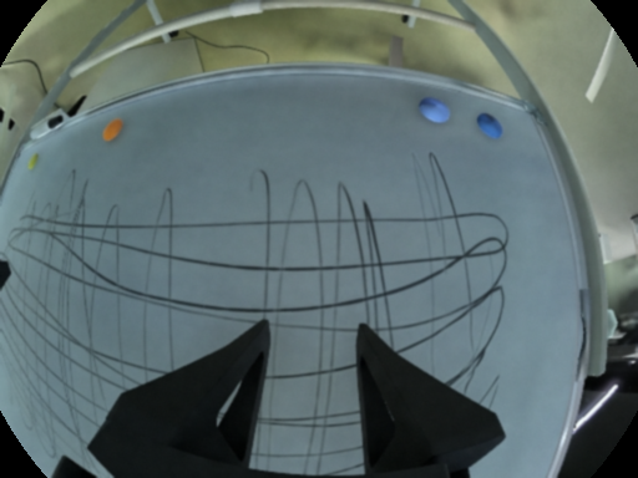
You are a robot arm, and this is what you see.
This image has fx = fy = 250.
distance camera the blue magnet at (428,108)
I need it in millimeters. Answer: I'd estimate 173 mm.
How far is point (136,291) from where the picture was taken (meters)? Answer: Estimated at 0.144 m.
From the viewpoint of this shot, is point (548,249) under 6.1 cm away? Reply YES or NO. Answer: NO
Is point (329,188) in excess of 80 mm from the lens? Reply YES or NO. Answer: YES
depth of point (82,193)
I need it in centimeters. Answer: Looks like 17.0 cm.
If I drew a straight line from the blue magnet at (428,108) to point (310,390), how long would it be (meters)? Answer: roughly 0.222 m
